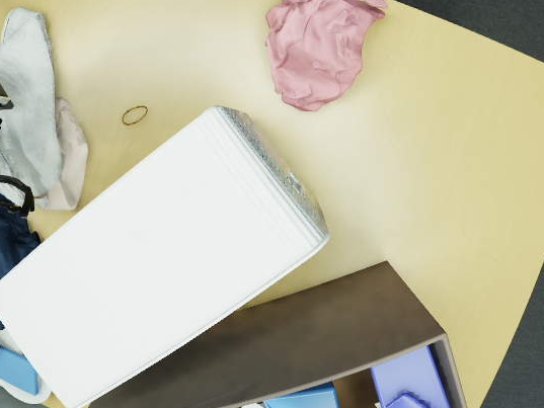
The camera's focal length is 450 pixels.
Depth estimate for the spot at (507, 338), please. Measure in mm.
About 736 mm
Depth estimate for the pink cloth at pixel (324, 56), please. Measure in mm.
About 540 mm
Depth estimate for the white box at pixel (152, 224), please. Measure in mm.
About 415 mm
